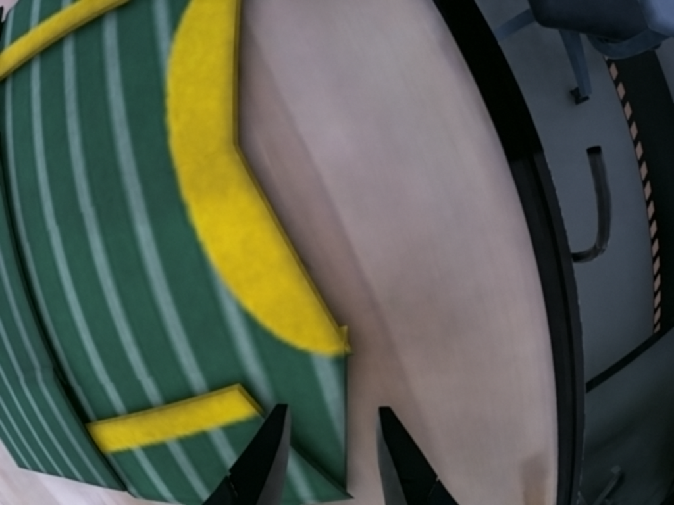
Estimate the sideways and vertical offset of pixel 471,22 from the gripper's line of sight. Right by 0.054 m, up by 0.135 m
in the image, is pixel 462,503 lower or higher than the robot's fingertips Lower
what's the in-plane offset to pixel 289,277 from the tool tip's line Left by 0.015 m, up by 0.041 m
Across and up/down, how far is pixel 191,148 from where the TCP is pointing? Left by 0.050 m, up by 0.084 m
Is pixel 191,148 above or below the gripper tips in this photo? Above
